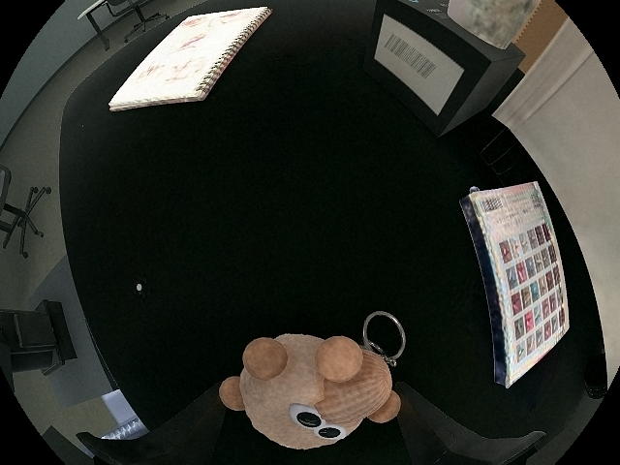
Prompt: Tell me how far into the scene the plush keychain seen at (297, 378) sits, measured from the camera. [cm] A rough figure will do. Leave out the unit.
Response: 8

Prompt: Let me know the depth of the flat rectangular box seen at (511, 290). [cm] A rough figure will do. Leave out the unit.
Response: 12

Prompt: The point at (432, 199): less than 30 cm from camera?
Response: yep

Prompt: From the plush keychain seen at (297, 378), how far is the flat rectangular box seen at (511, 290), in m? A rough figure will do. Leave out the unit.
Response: 0.15

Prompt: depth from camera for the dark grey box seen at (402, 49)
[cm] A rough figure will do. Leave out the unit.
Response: 13

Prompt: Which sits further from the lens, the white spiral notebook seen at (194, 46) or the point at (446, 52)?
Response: white spiral notebook seen at (194, 46)

